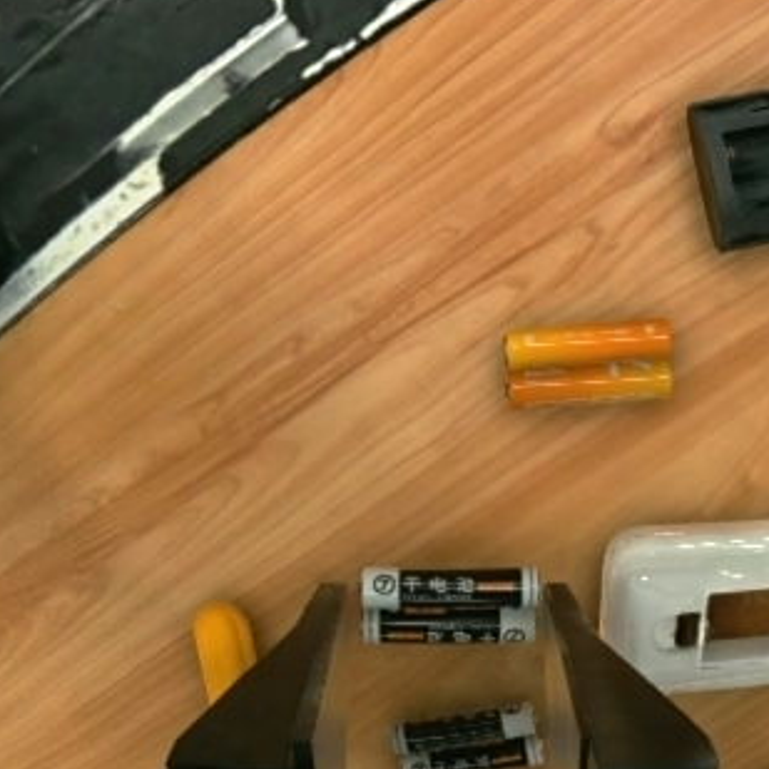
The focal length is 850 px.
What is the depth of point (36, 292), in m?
0.225
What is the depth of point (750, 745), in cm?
23.8
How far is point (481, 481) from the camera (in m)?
0.230
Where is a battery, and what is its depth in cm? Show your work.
Position in the image: (451, 630)
Edges: (360, 625), (537, 625)
Apparent size = 537 - 360 = 177 px
Real size ≈ 4.3 cm
Depth = focal length · real size / apparent size = 850 · 4.3 / 177 = 20.6 cm
